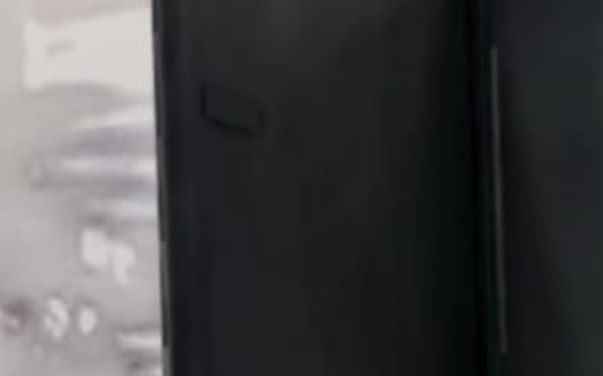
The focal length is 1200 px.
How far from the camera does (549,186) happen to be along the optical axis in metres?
0.297

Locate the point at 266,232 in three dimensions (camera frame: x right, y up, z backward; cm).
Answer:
(-0.6, -0.7, -18.9)

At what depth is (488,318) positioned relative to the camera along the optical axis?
0.969 ft

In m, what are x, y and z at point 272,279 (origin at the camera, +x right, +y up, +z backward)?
(-0.005, -0.014, -0.189)

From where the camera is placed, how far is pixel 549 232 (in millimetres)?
296

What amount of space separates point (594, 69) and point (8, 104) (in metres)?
0.177

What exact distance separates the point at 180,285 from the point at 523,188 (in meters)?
0.156

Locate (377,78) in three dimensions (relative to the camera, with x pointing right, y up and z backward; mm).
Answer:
(15, 22, -245)

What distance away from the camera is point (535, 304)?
295 mm

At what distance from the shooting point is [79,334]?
1.156 feet

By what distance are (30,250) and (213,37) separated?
203mm

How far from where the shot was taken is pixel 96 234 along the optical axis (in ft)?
1.159

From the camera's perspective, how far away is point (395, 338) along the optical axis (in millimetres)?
244

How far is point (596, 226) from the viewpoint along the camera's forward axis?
0.291 metres

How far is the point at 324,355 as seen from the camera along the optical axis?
0.208 metres
